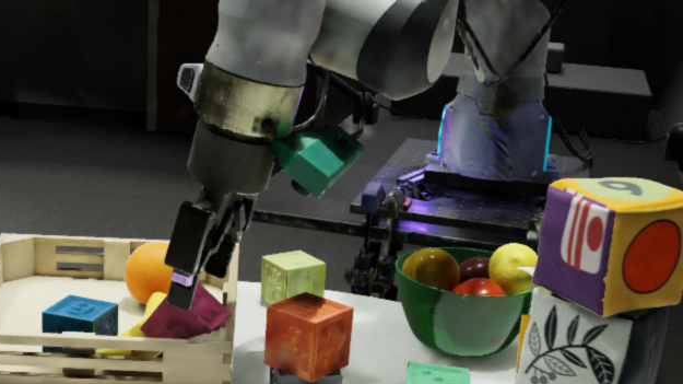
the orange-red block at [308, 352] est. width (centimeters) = 7.3
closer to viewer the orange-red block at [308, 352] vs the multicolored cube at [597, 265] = multicolored cube
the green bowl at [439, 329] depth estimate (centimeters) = 101.0
